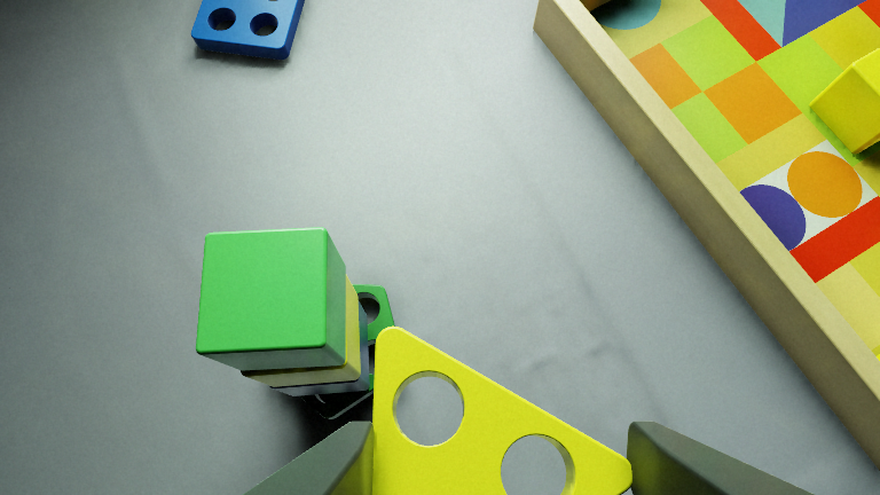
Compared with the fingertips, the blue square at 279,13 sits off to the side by 8 cm left.
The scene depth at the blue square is 27 cm.
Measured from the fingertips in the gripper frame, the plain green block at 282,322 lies 4 cm left, 1 cm up and 3 cm forward.
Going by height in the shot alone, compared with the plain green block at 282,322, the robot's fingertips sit lower.
